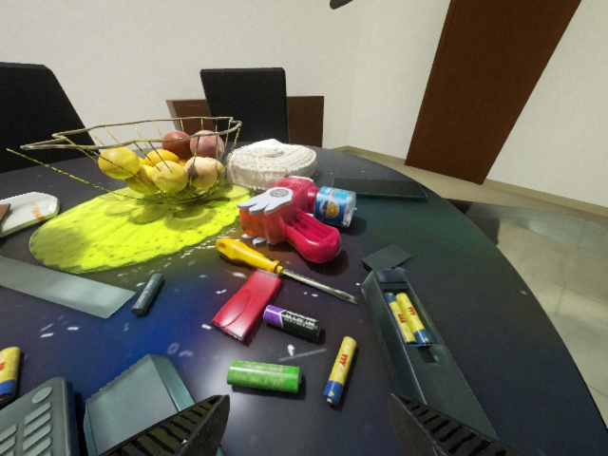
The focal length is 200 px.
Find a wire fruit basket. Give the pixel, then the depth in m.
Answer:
(38, 146), 0.215 m

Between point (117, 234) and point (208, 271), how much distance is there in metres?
0.175

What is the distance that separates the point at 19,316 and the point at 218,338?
0.197 metres

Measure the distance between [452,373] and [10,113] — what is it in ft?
3.847

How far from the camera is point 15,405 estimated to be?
0.118 meters

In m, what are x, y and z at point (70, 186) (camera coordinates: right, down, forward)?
(-0.528, -0.094, 0.444)

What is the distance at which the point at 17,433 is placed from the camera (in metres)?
0.107

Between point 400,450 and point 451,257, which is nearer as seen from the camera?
point 400,450

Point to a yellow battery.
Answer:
[333,392]

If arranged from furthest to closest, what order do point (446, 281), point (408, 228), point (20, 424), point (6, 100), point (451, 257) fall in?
point (6, 100)
point (408, 228)
point (451, 257)
point (446, 281)
point (20, 424)

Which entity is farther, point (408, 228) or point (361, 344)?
point (408, 228)

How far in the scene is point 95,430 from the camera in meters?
0.108

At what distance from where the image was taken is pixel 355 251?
0.835ft

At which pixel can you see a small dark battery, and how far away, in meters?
(148, 292), 0.194 meters

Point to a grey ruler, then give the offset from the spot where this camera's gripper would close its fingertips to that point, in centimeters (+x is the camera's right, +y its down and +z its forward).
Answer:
[38,276], offset (-30.3, -1.6, 13.8)

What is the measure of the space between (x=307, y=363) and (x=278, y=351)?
2.4cm

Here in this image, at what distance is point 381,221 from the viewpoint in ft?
1.019

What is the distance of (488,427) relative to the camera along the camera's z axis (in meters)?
0.105

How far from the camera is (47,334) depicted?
0.560 ft

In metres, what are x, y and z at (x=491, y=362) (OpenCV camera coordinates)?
(0.143, 0.103, 0.150)

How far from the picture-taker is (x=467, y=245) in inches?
10.29

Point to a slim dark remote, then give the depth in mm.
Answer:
(410, 372), 126 mm
